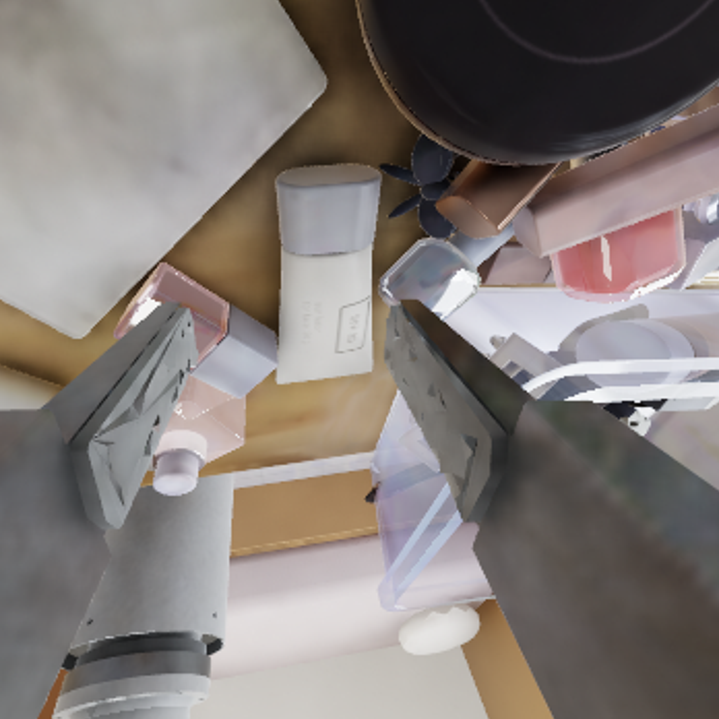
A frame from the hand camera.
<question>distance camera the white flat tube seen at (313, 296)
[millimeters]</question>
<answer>Roughly 120 millimeters.</answer>
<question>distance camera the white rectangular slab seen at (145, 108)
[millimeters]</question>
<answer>Roughly 69 millimeters.</answer>
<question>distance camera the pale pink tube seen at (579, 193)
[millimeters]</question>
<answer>Roughly 102 millimeters.</answer>
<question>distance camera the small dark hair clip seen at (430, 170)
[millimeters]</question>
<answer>Roughly 103 millimeters.</answer>
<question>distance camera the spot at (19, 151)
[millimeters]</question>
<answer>Roughly 64 millimeters.</answer>
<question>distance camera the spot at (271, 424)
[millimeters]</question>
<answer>Roughly 199 millimeters.</answer>
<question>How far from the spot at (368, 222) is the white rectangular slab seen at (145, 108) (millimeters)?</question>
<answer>Approximately 76 millimeters.</answer>
